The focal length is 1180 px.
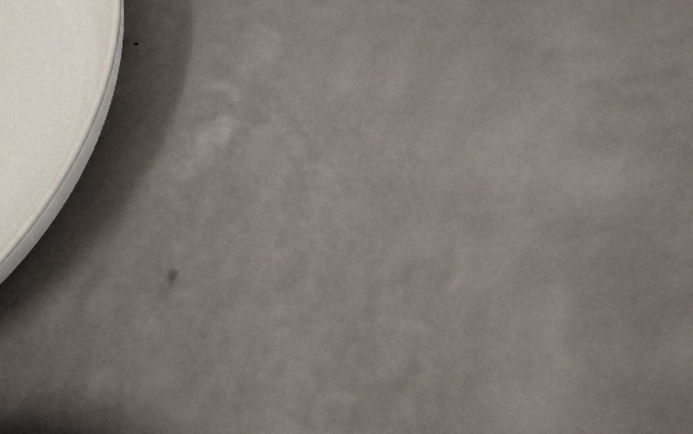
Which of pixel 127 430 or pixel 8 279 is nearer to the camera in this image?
pixel 127 430

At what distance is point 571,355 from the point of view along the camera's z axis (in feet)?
0.889

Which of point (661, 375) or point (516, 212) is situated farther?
point (516, 212)

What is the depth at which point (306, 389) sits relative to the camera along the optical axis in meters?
0.288

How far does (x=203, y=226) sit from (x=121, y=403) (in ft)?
0.172

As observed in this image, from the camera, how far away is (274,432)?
285 millimetres

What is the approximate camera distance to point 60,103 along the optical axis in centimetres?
35.5

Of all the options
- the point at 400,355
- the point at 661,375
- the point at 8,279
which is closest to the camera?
the point at 661,375

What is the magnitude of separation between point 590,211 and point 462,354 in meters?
0.047

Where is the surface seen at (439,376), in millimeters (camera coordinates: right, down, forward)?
(22, 38, 279)

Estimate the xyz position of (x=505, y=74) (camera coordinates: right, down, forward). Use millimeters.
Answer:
(42, -38, 314)

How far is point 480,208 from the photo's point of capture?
29.7 cm

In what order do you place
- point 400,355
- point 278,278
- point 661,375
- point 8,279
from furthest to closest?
1. point 8,279
2. point 278,278
3. point 400,355
4. point 661,375

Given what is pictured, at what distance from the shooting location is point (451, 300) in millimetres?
287

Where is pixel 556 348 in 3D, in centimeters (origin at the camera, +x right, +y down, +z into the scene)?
(4.8, 3.0, 27.3)

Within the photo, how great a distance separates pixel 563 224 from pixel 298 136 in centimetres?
8.0

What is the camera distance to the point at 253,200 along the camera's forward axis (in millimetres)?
320

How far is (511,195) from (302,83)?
0.241 feet

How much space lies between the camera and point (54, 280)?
12.95 inches

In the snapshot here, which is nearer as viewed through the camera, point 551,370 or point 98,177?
point 551,370

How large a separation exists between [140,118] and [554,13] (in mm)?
123

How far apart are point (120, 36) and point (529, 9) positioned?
113 mm

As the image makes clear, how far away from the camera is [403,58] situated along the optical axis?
0.327 metres
